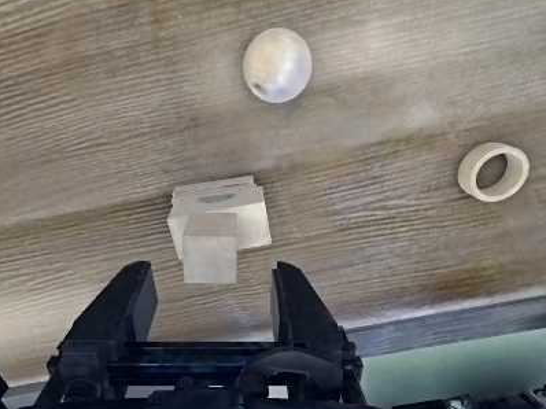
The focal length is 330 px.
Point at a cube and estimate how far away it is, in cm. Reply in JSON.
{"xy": [213, 235], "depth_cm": 17.5}
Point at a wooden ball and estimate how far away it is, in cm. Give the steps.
Location: (270, 55)
Opposite edges: (243, 65), (311, 65)
Apparent size = 311 − 243 = 68 px
True size ≈ 4.0 cm
Distance = focal length × true size / apparent size = 330 × 4.0 / 68 = 19.4 cm
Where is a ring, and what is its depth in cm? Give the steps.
Location: (520, 164)
Opposite edges: (465, 157), (521, 185)
Apparent size = √((521 − 465)² + (185 − 157)²) = 63 px
True size ≈ 4.4 cm
Distance = focal length × true size / apparent size = 330 × 4.4 / 63 = 23.0 cm
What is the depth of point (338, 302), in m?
0.303
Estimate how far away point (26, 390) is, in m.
0.334
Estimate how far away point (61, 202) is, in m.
0.264
